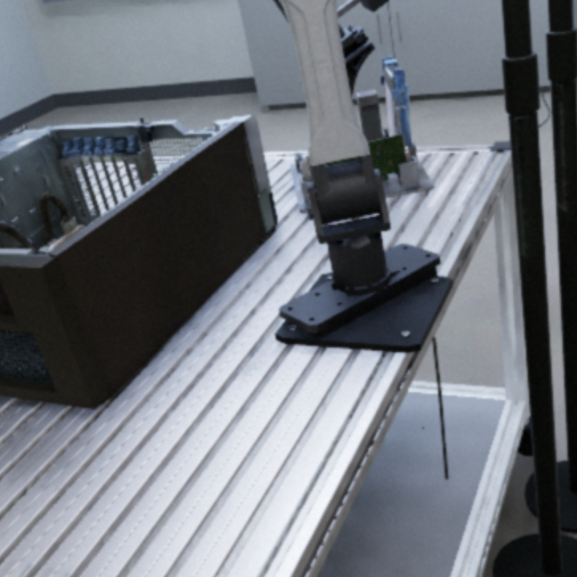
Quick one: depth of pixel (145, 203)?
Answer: Maybe 91 cm.
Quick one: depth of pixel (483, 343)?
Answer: Maybe 202 cm.
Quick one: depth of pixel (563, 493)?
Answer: Maybe 145 cm.
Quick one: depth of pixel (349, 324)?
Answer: Maybe 89 cm.
